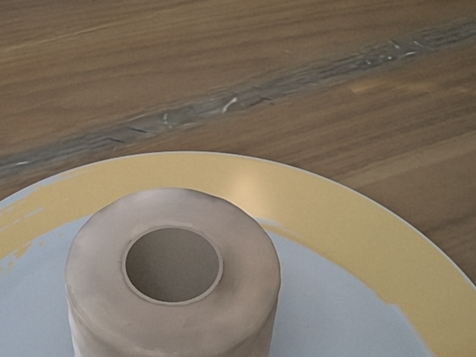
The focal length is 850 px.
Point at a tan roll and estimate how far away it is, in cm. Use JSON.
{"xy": [153, 262], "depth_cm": 30.2}
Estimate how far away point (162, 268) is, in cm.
30.6
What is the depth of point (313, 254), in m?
0.390
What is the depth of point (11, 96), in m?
0.474
